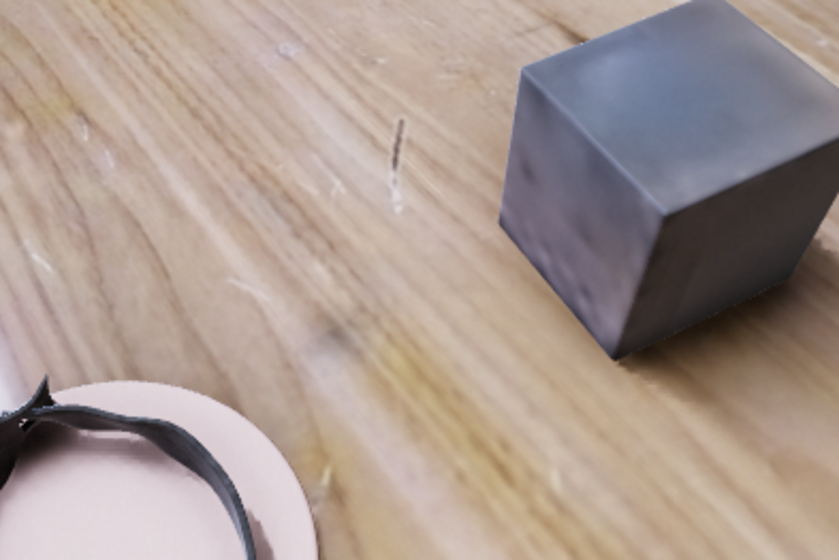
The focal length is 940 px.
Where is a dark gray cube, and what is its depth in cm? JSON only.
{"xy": [628, 204], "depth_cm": 19.7}
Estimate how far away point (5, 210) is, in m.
0.275
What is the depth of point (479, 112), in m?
0.284
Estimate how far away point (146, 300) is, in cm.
25.2
